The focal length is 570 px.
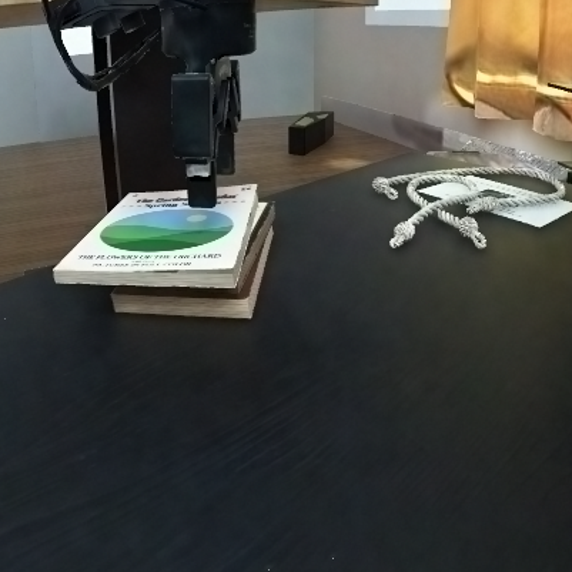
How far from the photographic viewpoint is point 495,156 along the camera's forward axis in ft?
6.340

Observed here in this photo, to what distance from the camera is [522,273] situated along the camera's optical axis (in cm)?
47.7

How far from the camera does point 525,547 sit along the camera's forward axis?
21.9 centimetres

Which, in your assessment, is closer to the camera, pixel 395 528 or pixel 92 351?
pixel 395 528

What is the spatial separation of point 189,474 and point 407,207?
461 mm

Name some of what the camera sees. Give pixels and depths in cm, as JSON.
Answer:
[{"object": "white paper", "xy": [529, 214], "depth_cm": 61.6}, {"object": "white rope", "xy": [468, 227], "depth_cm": 54.1}, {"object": "white picture cover book", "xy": [180, 236], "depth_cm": 43.8}]

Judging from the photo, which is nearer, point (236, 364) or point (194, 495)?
point (194, 495)

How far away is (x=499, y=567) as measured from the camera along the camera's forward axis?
0.211 metres

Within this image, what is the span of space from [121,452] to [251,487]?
0.072 m

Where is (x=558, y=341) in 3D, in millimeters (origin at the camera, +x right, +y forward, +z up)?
(194, 372, -42)

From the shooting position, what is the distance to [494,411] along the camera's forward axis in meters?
0.308

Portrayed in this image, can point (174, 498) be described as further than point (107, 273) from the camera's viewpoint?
No

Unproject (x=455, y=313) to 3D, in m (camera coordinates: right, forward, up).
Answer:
(0.128, 0.416, -0.022)

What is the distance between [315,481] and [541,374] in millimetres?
170

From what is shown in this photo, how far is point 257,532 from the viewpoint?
0.235m

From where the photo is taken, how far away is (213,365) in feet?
1.170

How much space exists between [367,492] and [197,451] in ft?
0.293

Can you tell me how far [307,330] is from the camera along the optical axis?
397 millimetres
